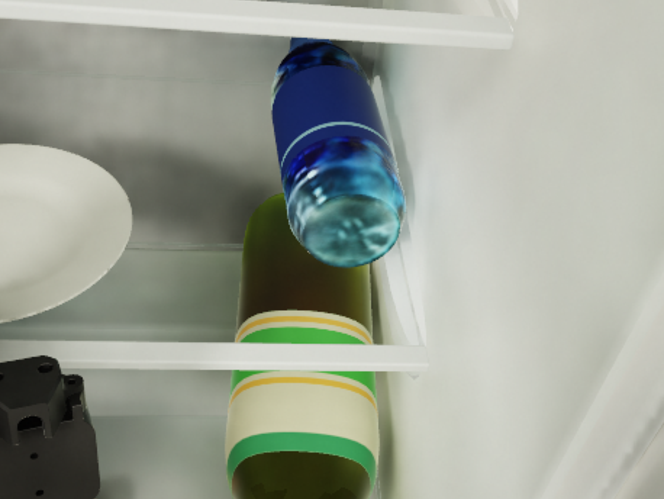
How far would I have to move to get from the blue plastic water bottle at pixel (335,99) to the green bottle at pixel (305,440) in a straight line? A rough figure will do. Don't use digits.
Twenty-one centimetres
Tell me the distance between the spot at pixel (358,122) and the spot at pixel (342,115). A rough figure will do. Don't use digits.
One centimetre
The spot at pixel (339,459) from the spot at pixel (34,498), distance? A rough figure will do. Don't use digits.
Twenty-one centimetres
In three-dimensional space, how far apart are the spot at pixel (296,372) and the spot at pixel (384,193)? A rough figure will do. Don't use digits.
Fourteen centimetres
